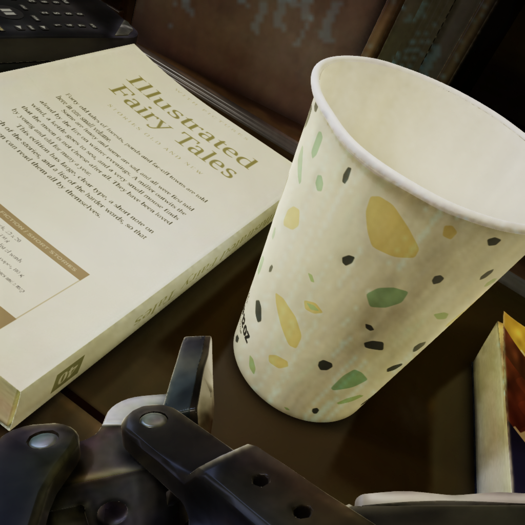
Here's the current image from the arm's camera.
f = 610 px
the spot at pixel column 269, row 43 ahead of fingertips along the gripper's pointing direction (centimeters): 24.4
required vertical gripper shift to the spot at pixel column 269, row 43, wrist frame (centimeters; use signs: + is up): 9.4
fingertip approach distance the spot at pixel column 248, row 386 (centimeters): 5.1
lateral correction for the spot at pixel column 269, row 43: left
